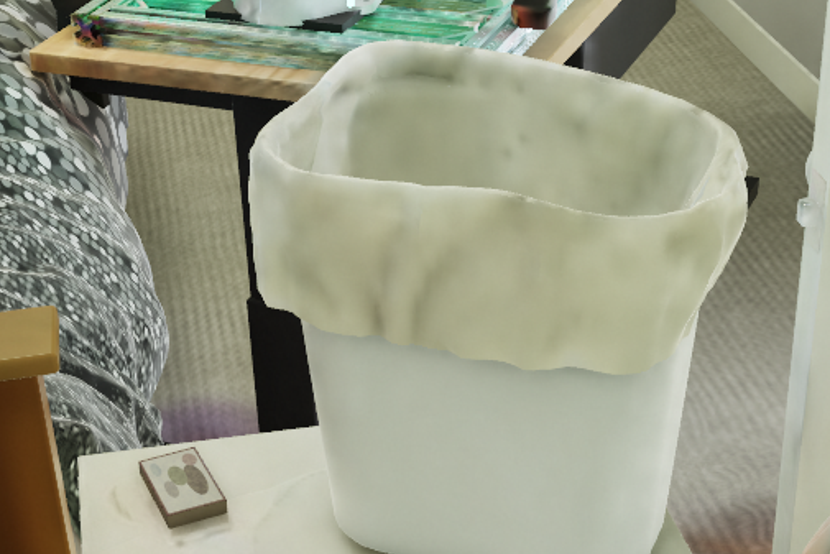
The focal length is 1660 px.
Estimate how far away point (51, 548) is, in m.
1.048
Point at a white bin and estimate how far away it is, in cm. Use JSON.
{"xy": [539, 244], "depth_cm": 89.4}
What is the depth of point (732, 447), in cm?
231.6
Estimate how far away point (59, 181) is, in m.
1.770
